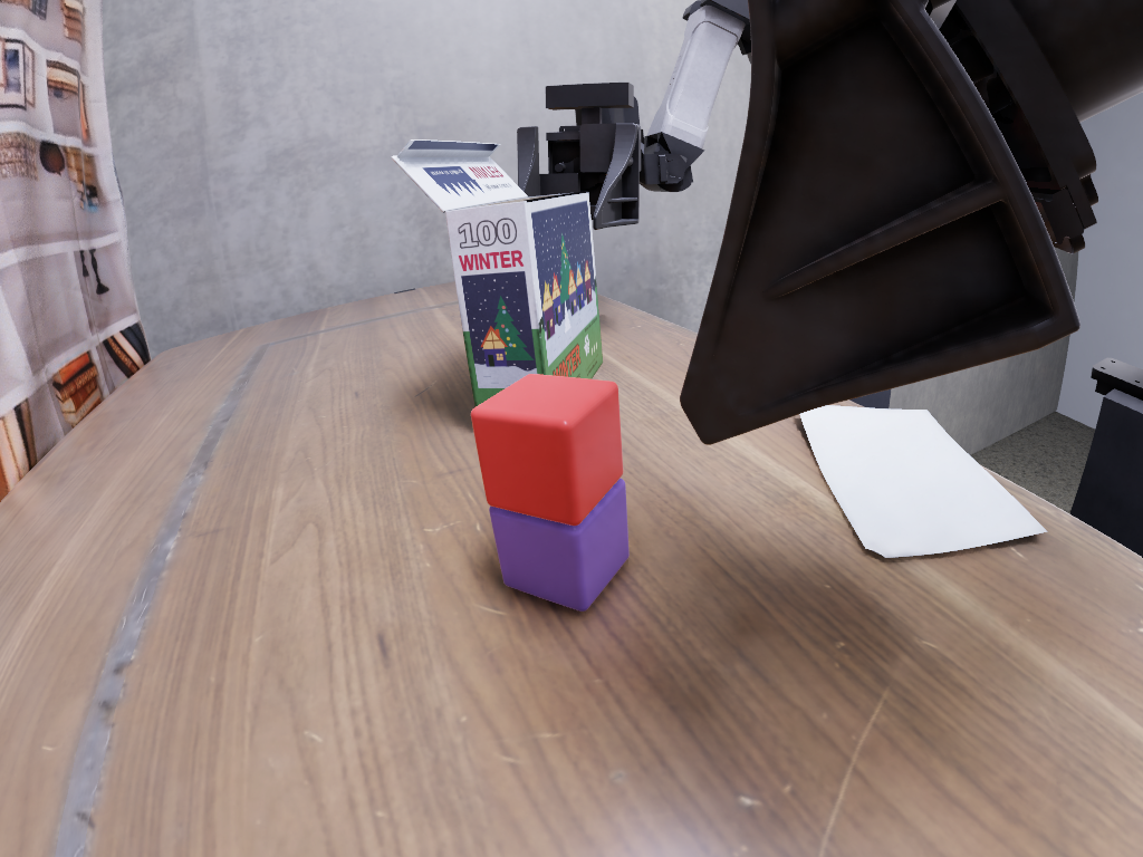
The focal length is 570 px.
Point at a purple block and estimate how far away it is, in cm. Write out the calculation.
Position in the image: (531, 568)
Endpoints: (500, 566), (628, 539)
Apparent size = sqrt((628 - 500)**2 + (566 - 539)**2) = 131 px
Actual size ~ 5.5 cm
Depth = focal length * actual size / apparent size = 570 * 5.5 / 131 = 23.9 cm
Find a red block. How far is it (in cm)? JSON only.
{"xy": [528, 443], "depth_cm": 19.3}
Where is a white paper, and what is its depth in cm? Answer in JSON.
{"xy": [925, 481], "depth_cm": 26.9}
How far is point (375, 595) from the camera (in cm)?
23.6
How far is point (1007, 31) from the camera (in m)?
0.06
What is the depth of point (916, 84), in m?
0.07
